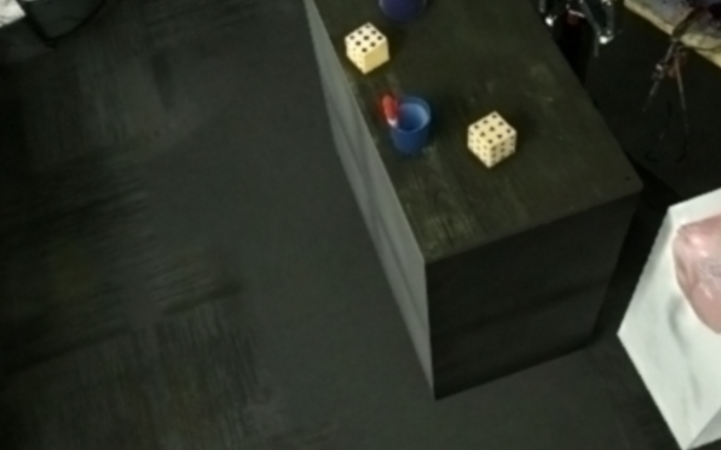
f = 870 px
depth of the point at (x=697, y=260)	1.55 metres
Euclidean the puzzle cube at (x=500, y=134)–the blue cup at (x=418, y=115)	0.15 metres
the blue cup at (x=418, y=115) camera distance	1.53 metres
sensor-to-puzzle cube at (x=500, y=134) distance	1.47 metres
